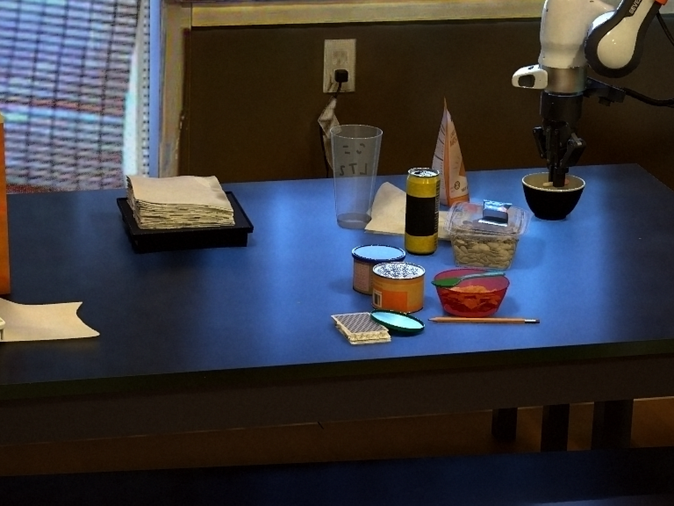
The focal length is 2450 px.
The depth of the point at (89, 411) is 3.67m.
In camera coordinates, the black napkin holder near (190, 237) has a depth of 4.20m.
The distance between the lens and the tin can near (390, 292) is 3.91m.
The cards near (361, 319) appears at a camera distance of 3.85m.
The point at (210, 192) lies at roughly 4.29m from the camera.
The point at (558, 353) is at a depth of 3.81m.
